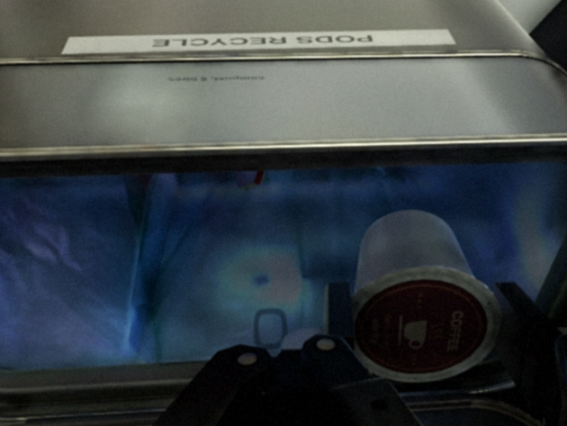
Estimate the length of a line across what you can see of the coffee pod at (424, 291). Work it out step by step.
Actual size ≈ 5.9 cm
Opposite edges: (419, 210), (431, 380)
Size in the image = √((431 − 419)² + (380 − 210)²) = 170 px
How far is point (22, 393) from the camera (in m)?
0.19
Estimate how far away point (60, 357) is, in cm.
20.6
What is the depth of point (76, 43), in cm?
15.7
